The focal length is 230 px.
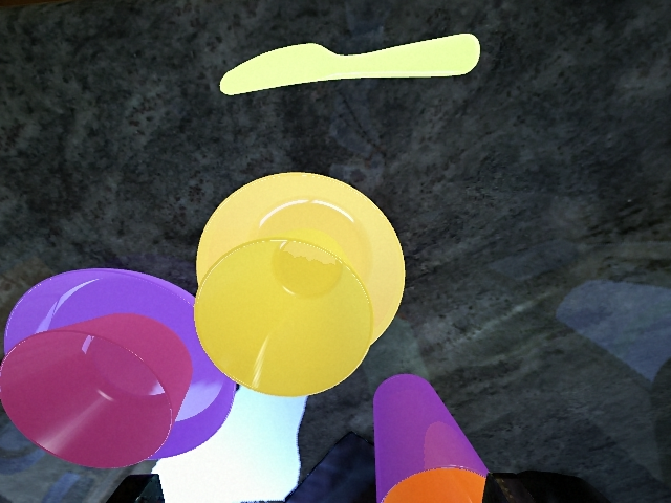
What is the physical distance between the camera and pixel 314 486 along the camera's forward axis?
0.823 feet

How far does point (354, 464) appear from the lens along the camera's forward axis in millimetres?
241

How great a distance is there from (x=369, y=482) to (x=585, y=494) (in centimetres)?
22.0

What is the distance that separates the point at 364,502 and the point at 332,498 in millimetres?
35

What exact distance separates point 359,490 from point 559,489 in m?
0.208

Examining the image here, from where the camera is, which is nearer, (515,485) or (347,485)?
(515,485)

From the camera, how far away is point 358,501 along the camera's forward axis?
25.3 centimetres

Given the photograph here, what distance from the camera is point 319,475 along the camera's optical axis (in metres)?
0.247

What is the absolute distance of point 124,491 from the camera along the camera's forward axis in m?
0.055

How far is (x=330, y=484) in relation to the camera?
0.249 m

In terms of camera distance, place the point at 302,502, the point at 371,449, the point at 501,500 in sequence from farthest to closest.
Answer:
the point at 302,502 → the point at 371,449 → the point at 501,500

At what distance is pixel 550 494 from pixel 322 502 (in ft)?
0.774

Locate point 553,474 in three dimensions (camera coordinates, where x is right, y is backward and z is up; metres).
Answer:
(0.229, -0.246, -0.235)

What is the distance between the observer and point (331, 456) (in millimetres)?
239

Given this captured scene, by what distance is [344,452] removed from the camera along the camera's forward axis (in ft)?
0.780

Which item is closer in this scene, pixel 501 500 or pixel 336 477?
pixel 501 500

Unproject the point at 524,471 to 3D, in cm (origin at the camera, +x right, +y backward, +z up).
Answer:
(20.0, -24.6, -23.2)
